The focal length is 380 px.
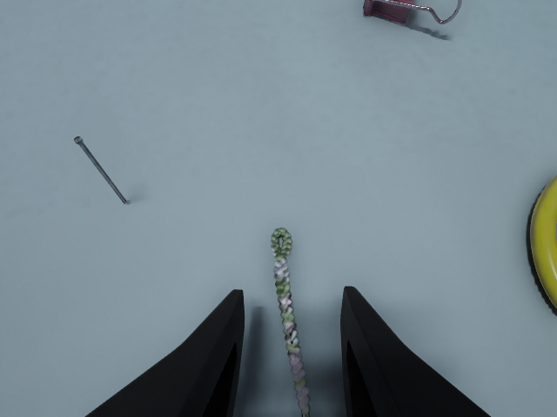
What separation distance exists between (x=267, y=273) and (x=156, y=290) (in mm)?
41

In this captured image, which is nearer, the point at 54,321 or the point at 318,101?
the point at 54,321

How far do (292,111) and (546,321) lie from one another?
0.12 metres

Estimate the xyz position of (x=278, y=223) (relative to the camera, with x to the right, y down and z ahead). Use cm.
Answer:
(0.0, 0.6, 14.8)

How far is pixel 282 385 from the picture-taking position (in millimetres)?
127

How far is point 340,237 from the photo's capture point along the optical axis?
14.5 cm

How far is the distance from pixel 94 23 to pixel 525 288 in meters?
0.22

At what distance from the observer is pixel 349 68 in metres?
0.17

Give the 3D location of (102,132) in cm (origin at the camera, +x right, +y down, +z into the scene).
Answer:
(-7.7, -3.3, 16.5)

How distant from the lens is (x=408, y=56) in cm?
17.6

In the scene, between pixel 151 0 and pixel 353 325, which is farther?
pixel 151 0

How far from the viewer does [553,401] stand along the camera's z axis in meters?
0.12

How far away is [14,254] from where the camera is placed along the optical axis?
0.15 metres

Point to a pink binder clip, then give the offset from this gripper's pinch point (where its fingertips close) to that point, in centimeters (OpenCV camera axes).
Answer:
(396, 7), offset (5.1, -12.2, 6.5)

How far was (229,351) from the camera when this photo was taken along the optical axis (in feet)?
0.30

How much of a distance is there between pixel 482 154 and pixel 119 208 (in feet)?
0.49

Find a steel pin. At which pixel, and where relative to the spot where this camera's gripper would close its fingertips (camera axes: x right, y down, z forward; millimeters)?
[78, 142], offset (-64, -48, 2)

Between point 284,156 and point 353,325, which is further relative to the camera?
point 284,156

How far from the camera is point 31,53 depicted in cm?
18.2
